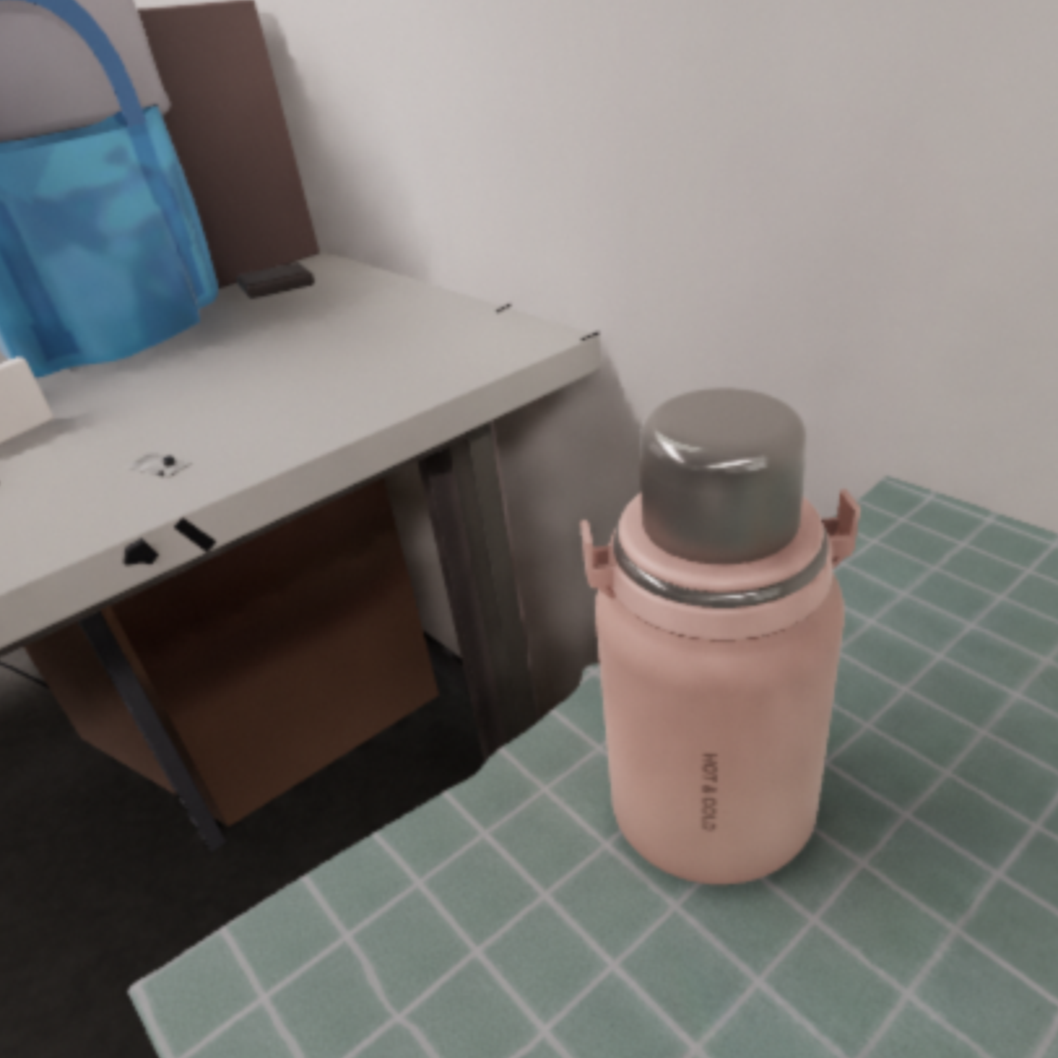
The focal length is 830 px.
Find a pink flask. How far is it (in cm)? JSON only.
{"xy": [695, 794], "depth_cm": 35.2}
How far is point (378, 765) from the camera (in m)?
1.440
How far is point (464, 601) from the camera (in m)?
1.071
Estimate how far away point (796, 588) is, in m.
0.307
